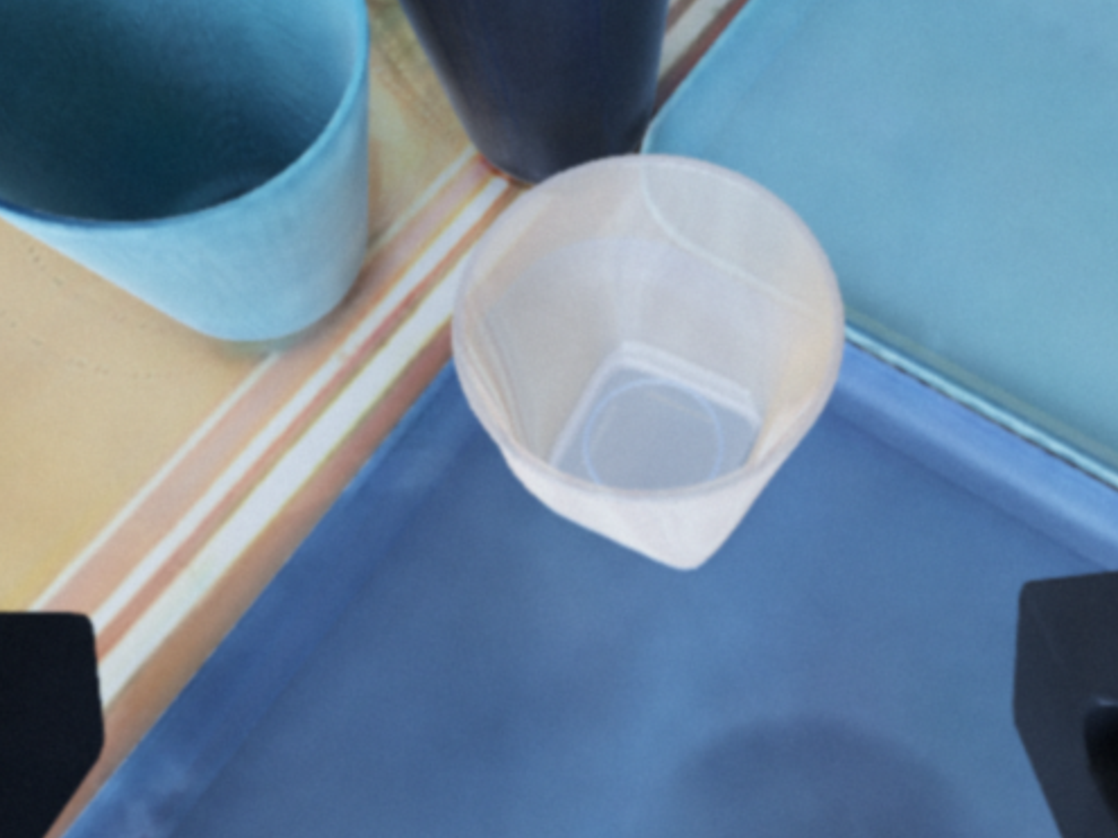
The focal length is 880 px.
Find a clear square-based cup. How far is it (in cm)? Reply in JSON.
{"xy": [617, 326], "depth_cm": 22.1}
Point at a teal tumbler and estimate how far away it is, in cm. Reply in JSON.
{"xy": [127, 150], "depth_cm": 22.0}
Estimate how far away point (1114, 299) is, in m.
0.25
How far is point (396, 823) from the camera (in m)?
0.20
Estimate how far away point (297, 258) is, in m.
0.19
